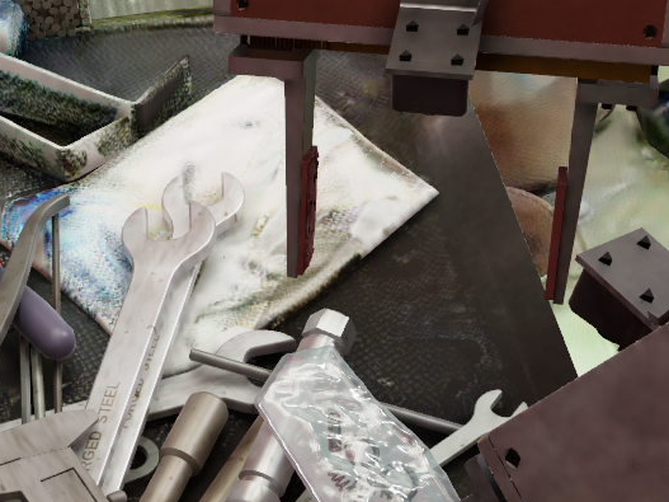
sensor-to-screwdriver at pixel (38,318) distance: 67 centimetres
straight-line distance the screwdriver at pixel (38,318) to the point at (543,262): 119 centimetres
the point at (114,74) camera depth: 82 centimetres
